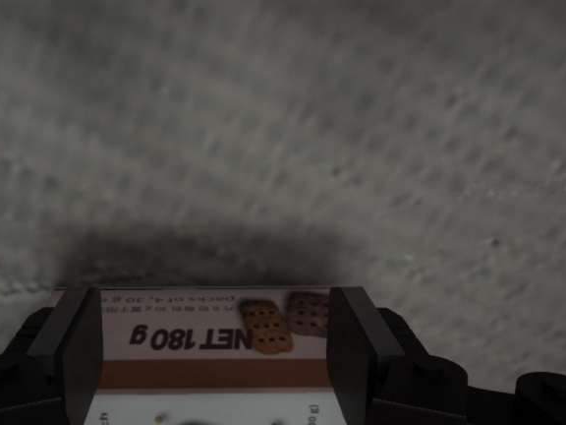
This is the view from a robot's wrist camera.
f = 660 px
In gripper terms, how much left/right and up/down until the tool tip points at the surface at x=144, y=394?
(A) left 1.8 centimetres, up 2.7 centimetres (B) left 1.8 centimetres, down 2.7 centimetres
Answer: (B) left 1.8 centimetres, down 2.7 centimetres
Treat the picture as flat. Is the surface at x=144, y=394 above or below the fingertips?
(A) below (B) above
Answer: (A) below
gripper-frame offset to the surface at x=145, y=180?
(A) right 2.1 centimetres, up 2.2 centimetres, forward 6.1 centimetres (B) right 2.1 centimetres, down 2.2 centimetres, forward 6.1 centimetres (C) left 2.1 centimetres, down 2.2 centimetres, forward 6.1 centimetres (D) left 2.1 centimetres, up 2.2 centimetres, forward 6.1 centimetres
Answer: (D) left 2.1 centimetres, up 2.2 centimetres, forward 6.1 centimetres
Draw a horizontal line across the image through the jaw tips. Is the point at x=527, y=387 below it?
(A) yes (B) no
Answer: (A) yes
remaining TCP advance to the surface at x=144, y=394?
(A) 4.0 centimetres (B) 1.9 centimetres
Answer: (B) 1.9 centimetres
